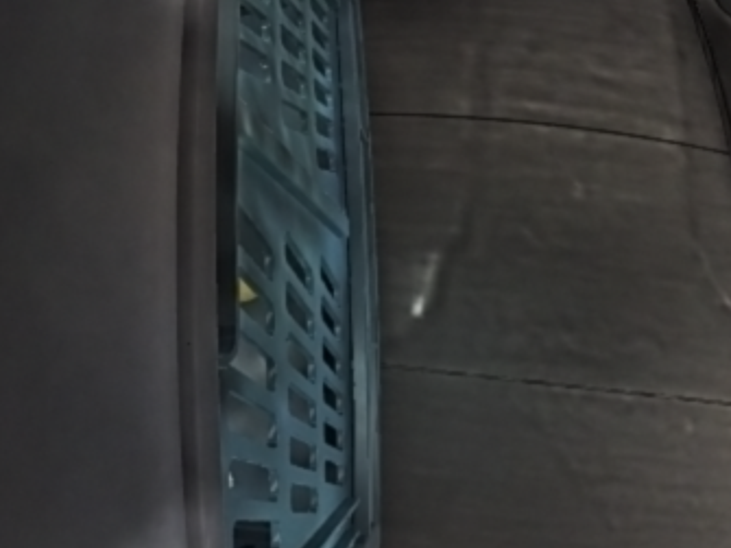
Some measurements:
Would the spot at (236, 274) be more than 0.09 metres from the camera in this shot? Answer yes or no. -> No.
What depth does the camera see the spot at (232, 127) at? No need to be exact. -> About 7 centimetres.
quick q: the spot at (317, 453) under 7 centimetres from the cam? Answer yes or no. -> No.
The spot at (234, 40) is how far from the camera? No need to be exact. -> About 7 centimetres.
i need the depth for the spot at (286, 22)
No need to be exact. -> About 11 centimetres.
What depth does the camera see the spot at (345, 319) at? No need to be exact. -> About 15 centimetres.
